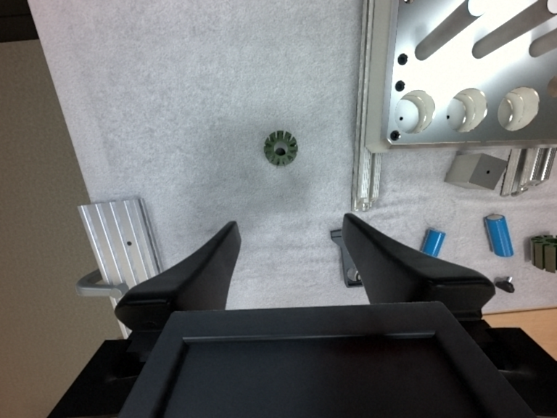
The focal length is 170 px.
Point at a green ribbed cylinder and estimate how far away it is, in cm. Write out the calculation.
Pixel: (290, 154)
Edges: (263, 149), (298, 149)
Apparent size = 298 - 263 = 35 px
Real size ≈ 4.0 cm
Distance = focal length × real size / apparent size = 170 × 4.0 / 35 = 19.4 cm
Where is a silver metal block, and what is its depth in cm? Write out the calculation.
Pixel: (479, 173)
Edges: (470, 189), (482, 153)
Apparent size = √((482 - 470)² + (189 - 153)²) = 38 px
Real size ≈ 5.1 cm
Distance = focal length × real size / apparent size = 170 × 5.1 / 38 = 22.8 cm
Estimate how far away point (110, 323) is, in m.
1.154
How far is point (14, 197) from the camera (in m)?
0.981
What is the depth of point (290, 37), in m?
0.207
